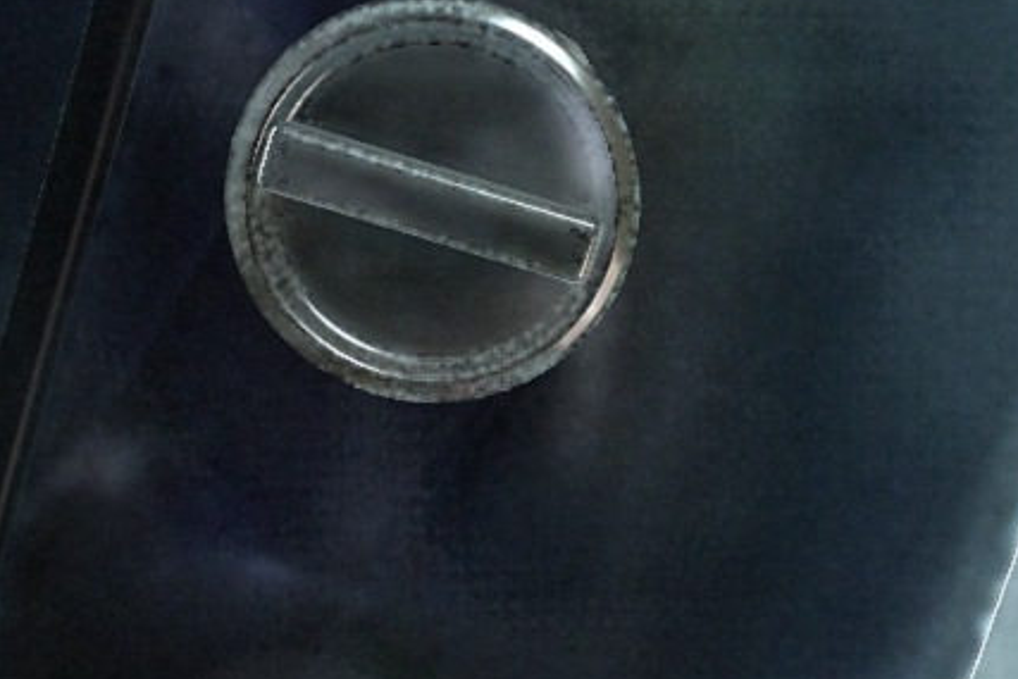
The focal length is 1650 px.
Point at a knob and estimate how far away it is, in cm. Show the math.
Location: (411, 156)
Edges: (224, 196), (638, 196)
Size in the image = 638 − 224 = 414 px
Physical size ≈ 4.1 cm
Depth = focal length × physical size / size in the image = 1650 × 4.1 / 414 = 16.3 cm
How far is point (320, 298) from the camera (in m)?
0.17
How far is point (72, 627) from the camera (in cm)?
21.6
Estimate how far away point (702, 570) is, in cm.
21.7
